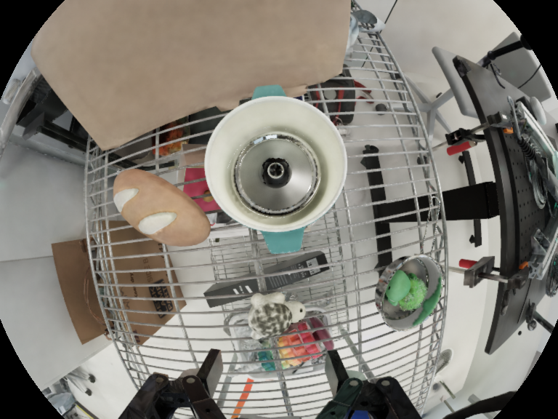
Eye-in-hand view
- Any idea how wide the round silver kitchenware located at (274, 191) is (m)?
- 0.099 m
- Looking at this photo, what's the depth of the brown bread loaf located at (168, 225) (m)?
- 0.176 m
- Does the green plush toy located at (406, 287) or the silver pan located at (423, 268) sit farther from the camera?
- The silver pan
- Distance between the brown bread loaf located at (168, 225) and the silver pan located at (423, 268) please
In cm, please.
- 30.9 cm
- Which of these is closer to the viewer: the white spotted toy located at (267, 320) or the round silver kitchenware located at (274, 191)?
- The white spotted toy
